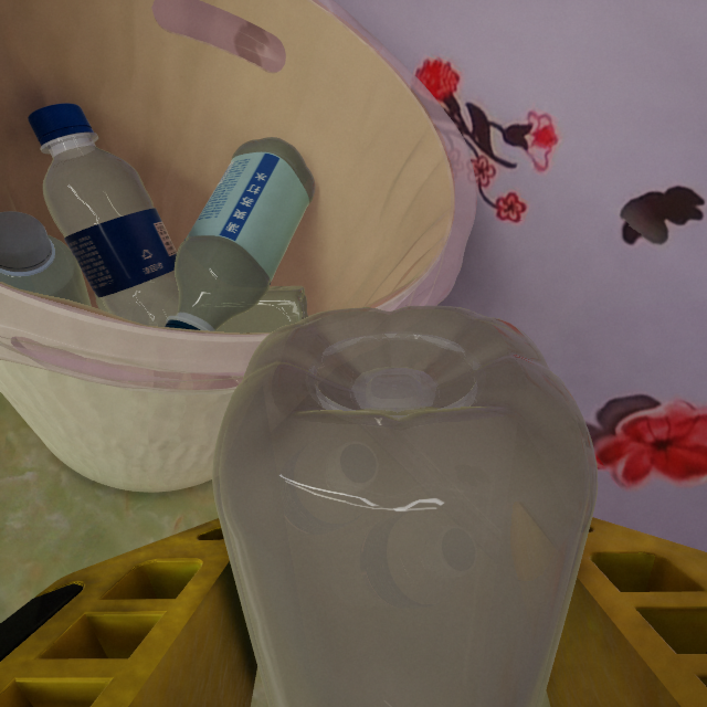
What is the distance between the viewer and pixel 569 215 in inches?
11.42

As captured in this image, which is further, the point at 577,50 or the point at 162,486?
the point at 162,486

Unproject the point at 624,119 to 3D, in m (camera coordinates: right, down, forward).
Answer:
(0.152, -0.131, 0.247)

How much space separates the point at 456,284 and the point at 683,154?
168 mm

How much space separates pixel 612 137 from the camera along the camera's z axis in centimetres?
25.4

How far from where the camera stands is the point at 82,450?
0.27 meters

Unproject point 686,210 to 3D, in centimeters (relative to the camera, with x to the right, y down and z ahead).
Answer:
(19.1, -8.2, 25.2)

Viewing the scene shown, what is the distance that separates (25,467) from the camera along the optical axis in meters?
0.35

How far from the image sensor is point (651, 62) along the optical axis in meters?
0.23

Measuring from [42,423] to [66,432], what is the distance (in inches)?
0.84

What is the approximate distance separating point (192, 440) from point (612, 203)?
286 mm

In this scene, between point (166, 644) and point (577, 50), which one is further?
point (577, 50)

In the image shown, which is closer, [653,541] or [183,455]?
[653,541]

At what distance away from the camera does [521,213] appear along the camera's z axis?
0.31m

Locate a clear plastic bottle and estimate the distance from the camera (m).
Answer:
(400, 444), 0.048 m

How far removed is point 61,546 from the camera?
1.097 feet

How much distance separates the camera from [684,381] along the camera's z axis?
0.30m

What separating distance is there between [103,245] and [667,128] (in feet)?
1.07
